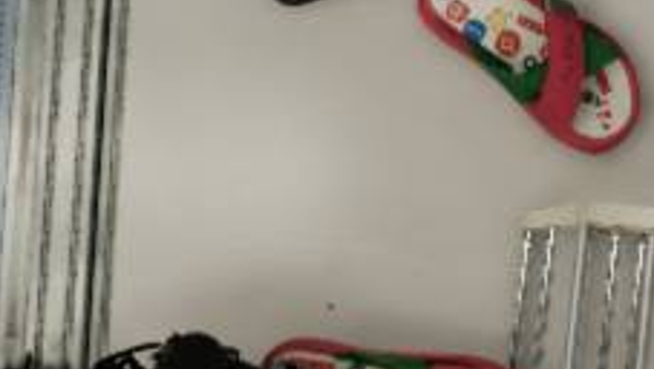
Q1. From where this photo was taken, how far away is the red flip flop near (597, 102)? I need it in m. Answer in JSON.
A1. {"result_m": 1.63}

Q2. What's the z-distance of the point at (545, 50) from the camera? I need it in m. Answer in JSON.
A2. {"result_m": 1.63}

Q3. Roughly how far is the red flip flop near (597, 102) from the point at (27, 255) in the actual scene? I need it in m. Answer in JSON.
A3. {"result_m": 0.61}

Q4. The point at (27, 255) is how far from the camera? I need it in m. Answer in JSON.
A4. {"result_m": 1.64}

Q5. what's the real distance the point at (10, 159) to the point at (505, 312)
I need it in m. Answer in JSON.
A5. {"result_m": 0.54}

